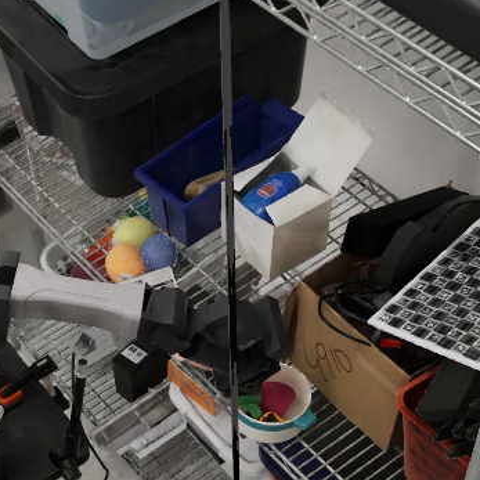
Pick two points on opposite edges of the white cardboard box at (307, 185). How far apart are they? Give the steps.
Real size ≈ 31.1 cm
Edges: (238, 253), (368, 127)
Size in the image = sqrt((368 - 238)^2 + (253 - 127)^2) = 181 px
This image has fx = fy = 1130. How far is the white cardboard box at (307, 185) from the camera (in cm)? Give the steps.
Distance from the camera = focal length * real size / size in the image = 1130 * 31.1 / 181 = 194.2 cm
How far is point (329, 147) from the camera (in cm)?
190.7
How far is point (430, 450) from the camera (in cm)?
154.9
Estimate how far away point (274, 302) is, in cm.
161.4
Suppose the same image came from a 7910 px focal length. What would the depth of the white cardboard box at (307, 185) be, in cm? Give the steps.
Distance from the camera = focal length * real size / size in the image = 7910 * 31.1 / 181 = 1359.1 cm
